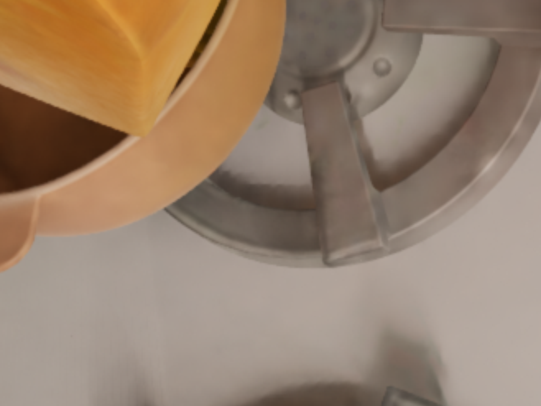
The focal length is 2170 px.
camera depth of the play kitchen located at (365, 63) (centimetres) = 58.0
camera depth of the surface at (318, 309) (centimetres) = 57.8
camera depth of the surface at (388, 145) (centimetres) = 58.2
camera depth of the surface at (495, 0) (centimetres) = 55.6
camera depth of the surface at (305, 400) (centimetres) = 57.2
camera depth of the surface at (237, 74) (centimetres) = 52.1
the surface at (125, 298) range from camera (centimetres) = 59.9
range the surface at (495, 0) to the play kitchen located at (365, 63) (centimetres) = 4.3
